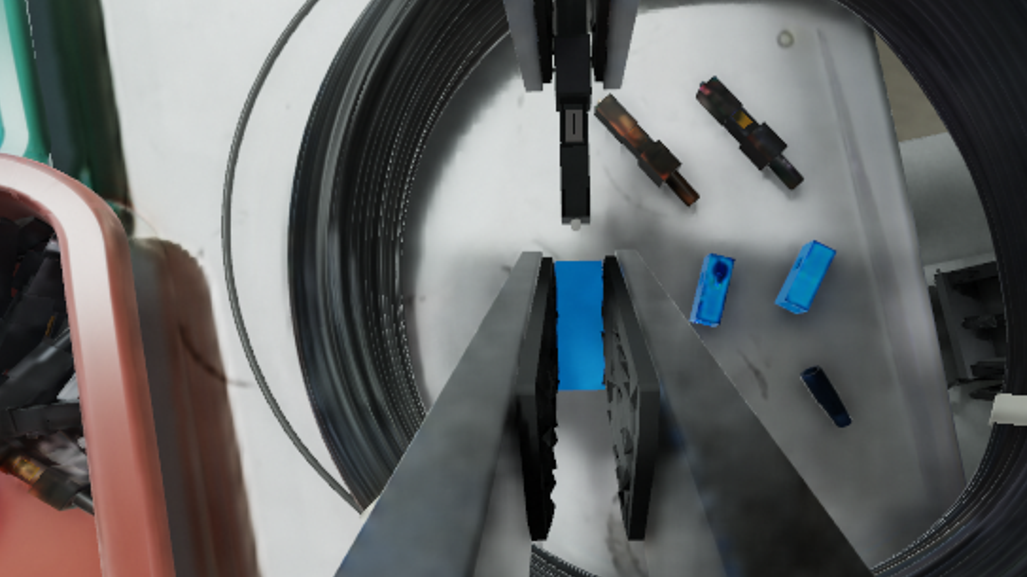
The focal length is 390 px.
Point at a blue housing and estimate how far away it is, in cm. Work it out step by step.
Pixel: (806, 267)
Edge pixels: (789, 309), (822, 244)
Size in pixels = sqrt((822 - 789)**2 + (309 - 244)**2) = 73 px
Actual size ~ 2.7 cm
Distance from the camera = focal length * actual size / size in pixels = 390 * 2.7 / 73 = 14.4 cm
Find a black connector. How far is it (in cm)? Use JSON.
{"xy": [574, 76], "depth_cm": 8.3}
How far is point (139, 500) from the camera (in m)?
0.121
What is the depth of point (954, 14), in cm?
13.6
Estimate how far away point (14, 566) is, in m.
0.141
